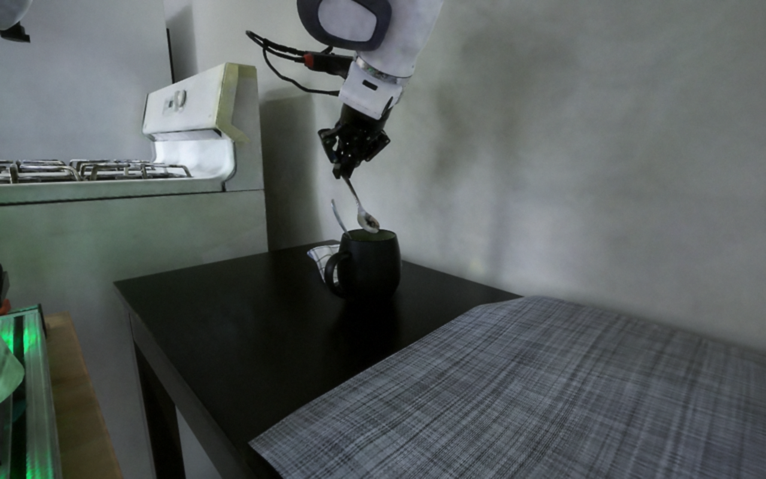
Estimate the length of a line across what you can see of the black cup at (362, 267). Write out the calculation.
Physical span ~ 12.2 cm
Edges: (325, 267), (401, 267)
Span in the image = 401 - 325 = 76 px
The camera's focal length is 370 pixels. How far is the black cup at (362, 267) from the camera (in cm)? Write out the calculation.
Depth = focal length * physical span / span in the image = 370 * 12.2 / 76 = 59.4 cm
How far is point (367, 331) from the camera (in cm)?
50.9
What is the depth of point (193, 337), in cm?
48.7
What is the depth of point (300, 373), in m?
0.411
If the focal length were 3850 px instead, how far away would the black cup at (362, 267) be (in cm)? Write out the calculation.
Depth = focal length * physical span / span in the image = 3850 * 12.2 / 76 = 618.0 cm
